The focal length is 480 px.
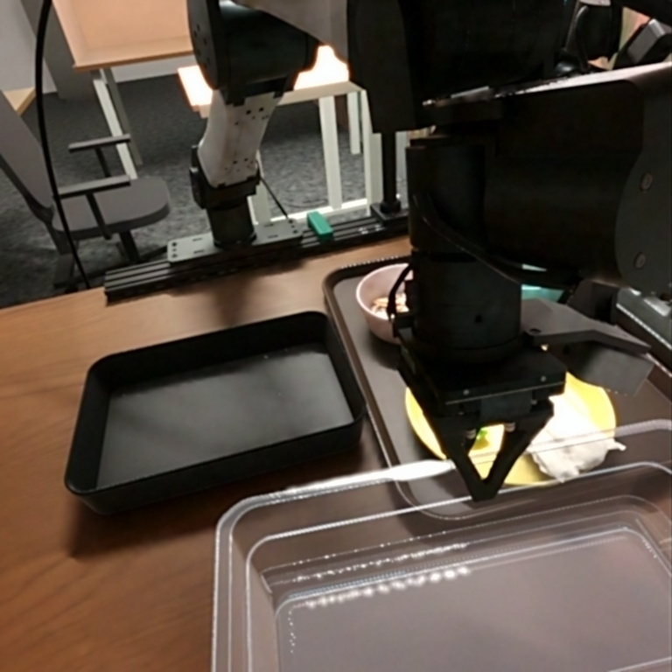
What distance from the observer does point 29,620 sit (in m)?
0.361

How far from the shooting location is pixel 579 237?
162 millimetres

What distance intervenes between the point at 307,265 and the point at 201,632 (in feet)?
1.661

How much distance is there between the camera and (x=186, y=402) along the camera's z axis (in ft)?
1.713

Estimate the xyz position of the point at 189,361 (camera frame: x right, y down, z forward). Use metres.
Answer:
(-0.170, 0.030, 0.558)

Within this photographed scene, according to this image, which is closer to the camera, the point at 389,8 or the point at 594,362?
the point at 389,8

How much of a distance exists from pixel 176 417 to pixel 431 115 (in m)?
0.411

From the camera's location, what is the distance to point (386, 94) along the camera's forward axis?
0.678ft

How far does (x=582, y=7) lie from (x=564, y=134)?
0.589 metres

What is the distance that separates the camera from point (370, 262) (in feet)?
2.260

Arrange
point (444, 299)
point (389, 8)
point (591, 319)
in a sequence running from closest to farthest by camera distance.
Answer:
point (389, 8) → point (444, 299) → point (591, 319)

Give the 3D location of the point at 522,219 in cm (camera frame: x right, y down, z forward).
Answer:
(7.0, -4.4, 18.1)

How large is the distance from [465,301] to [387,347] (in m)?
0.329

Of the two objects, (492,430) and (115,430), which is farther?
(115,430)

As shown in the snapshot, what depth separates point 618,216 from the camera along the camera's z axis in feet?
0.487

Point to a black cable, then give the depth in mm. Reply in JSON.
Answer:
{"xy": [38, 50], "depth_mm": 565}

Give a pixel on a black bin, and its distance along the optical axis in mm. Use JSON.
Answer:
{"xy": [229, 395], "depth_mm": 525}

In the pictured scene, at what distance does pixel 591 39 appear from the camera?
60.3cm

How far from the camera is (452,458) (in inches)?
10.45
